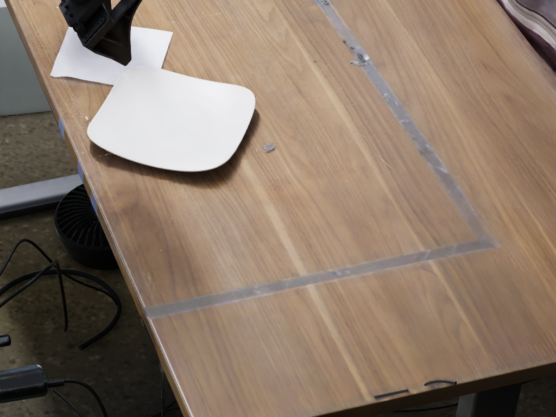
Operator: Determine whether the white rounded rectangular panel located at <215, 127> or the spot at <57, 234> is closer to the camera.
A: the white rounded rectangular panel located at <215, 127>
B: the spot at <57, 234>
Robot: A
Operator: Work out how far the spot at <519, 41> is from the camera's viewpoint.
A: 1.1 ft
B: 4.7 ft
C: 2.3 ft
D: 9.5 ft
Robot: D
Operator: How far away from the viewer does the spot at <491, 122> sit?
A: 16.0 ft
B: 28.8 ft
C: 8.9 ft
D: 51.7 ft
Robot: C
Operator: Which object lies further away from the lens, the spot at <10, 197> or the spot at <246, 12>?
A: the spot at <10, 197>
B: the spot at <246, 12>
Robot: A
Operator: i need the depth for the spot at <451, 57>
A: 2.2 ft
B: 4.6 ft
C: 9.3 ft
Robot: C
